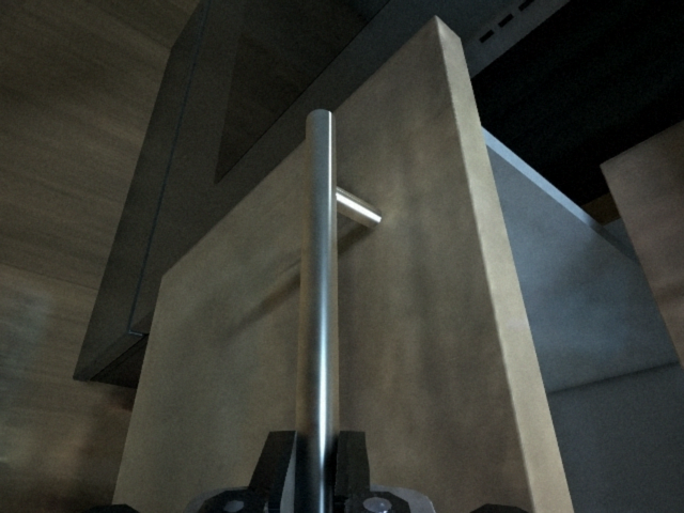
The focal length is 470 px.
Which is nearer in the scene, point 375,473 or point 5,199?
point 375,473

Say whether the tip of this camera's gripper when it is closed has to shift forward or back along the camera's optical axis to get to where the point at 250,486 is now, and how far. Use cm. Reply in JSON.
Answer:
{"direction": "back", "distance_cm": 3.1}

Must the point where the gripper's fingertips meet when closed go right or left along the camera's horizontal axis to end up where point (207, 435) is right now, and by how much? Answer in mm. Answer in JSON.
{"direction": "left", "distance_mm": 60}

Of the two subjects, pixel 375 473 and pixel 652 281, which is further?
pixel 652 281

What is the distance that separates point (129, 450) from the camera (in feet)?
1.018

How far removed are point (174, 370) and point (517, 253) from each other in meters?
0.232

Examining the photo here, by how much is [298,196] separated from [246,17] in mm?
454

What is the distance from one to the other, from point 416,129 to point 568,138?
14.4cm

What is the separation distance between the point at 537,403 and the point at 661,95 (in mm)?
220

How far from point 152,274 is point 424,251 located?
43.9 cm

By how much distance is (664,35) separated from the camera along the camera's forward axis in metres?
0.226

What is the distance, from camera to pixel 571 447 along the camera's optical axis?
53.5cm

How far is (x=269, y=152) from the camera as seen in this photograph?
37.7 centimetres

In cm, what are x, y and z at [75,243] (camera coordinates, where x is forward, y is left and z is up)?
(74.3, 41.9, 2.1)

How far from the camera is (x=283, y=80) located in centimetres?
40.7

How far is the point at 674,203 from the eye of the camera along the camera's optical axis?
24.5 centimetres

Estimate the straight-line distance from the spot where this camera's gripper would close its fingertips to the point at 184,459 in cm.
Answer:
14.9

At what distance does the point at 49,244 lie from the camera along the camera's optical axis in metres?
0.717

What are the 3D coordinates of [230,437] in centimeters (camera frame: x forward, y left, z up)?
(21.5, 5.1, -8.3)

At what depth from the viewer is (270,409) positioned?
0.197 meters

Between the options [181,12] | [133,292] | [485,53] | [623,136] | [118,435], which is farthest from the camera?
[181,12]

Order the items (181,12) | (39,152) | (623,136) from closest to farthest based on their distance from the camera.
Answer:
1. (623,136)
2. (39,152)
3. (181,12)

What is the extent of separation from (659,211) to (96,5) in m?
1.102

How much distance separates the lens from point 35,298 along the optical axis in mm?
674

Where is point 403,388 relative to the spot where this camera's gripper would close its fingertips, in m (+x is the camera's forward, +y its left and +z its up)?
(0.020, -0.025, 0.016)

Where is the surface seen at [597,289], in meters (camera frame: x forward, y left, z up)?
(0.349, -0.189, -0.024)

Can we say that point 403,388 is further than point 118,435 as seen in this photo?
No
